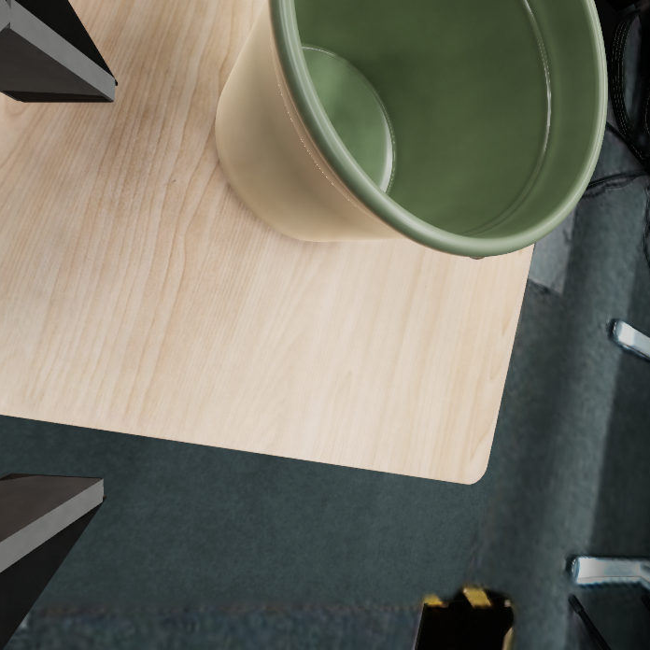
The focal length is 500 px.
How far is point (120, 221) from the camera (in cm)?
34.9
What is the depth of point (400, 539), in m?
1.225
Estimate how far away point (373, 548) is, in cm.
118.5
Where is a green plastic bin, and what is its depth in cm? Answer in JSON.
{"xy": [487, 145], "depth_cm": 37.3}
